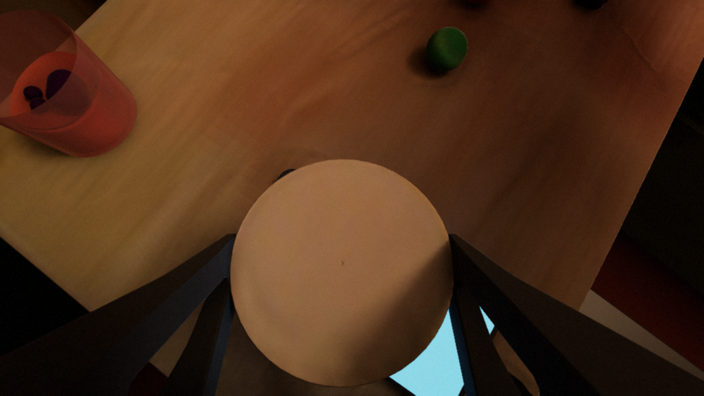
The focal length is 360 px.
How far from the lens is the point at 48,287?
0.60m

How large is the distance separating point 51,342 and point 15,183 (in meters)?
0.25

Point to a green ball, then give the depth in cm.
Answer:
(445,49), 23.7 cm

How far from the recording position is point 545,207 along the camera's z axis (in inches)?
9.24

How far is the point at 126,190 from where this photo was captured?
0.783 ft

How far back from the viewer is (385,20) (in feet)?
0.90

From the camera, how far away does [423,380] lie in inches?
7.84

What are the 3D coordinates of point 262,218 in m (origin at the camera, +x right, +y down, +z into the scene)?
(-0.029, 0.007, 0.118)

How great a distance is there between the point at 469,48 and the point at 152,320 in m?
0.27

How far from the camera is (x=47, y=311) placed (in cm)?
64.2

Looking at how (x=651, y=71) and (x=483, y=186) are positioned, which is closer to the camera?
(x=483, y=186)

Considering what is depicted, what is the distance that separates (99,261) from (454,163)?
0.24 metres

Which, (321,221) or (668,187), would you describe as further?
(668,187)

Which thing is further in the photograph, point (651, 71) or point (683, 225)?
point (683, 225)

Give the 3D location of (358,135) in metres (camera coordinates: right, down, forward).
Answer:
(0.004, -0.043, 0.249)

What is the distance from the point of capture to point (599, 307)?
0.62 metres

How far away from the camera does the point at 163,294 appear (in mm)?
79

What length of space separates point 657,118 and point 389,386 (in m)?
0.25
